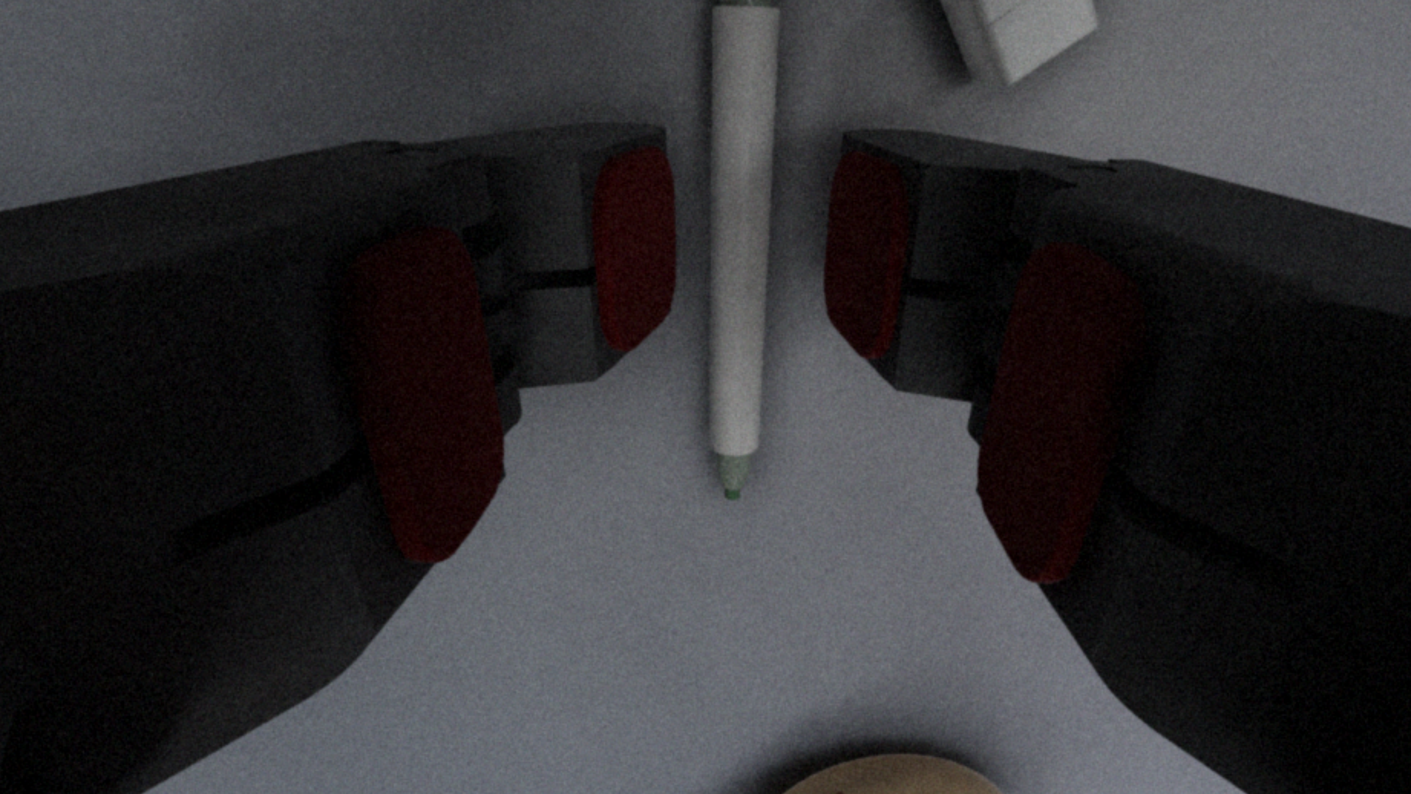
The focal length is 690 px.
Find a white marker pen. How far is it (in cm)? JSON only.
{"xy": [748, 78], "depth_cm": 13.0}
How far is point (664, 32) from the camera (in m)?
0.136
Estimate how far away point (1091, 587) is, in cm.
6.1
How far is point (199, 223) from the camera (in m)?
0.052
